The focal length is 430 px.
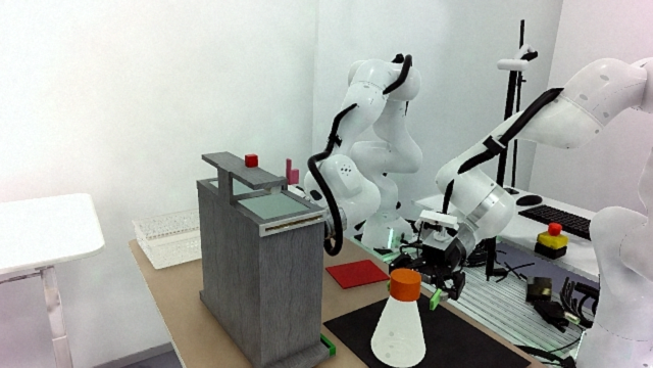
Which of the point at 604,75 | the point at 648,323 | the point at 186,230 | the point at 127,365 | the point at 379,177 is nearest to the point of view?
the point at 604,75

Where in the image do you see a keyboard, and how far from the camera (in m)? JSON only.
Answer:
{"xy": [542, 216], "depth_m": 1.757}

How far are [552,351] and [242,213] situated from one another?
0.880 meters

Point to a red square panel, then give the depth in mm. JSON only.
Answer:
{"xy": [360, 270], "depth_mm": 1169}

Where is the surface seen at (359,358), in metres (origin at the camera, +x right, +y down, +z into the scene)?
(0.065, 0.340, 0.843)

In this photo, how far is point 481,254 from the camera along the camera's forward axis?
1510 millimetres

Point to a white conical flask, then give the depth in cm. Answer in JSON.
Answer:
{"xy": [402, 335], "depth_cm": 79.9}

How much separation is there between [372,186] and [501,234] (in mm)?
775

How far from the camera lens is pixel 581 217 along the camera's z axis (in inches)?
69.34

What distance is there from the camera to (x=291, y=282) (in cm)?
76.8

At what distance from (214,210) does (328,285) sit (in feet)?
1.293

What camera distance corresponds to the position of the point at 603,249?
0.946 metres

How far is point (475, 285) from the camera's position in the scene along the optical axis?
4.613 ft

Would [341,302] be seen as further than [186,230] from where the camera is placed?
No

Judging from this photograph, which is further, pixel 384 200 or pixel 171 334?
pixel 384 200

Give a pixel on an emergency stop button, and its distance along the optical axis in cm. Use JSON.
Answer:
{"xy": [555, 246], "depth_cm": 141.5}

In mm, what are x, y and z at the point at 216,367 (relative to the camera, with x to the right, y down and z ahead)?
(-205, 343, 808)

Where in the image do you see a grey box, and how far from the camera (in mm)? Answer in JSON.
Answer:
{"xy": [282, 304], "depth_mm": 769}

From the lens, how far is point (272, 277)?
2.430ft

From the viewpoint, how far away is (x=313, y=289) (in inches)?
31.74

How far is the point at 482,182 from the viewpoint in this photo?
3.003 feet

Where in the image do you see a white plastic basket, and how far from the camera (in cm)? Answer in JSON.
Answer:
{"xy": [183, 241], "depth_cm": 115.7}

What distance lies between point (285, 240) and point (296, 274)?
0.248 ft
